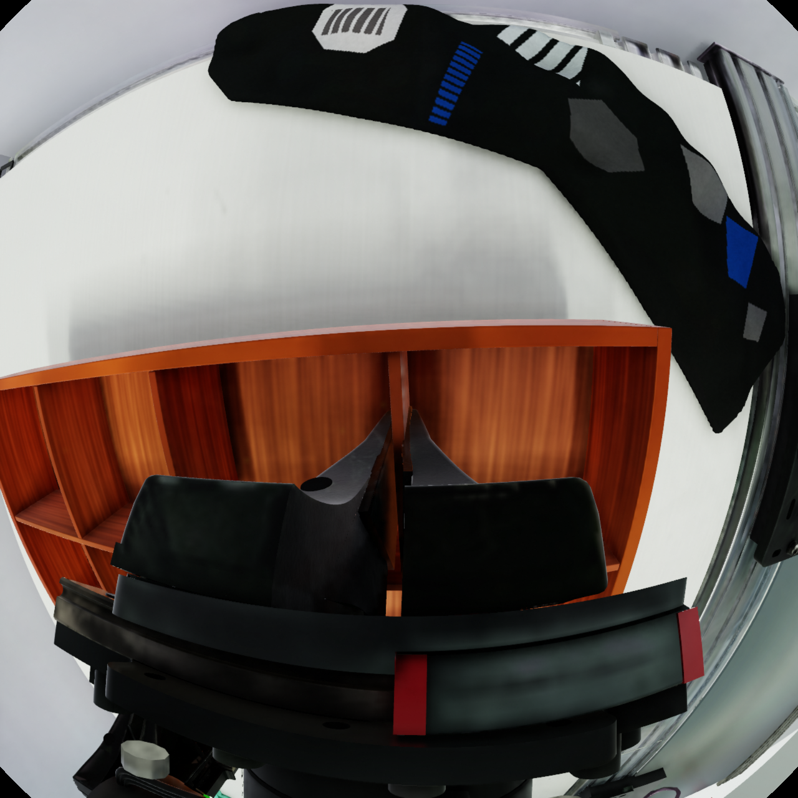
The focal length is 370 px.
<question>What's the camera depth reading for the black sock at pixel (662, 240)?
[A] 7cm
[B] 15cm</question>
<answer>B</answer>
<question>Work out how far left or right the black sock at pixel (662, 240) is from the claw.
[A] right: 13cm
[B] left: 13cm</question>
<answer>A</answer>
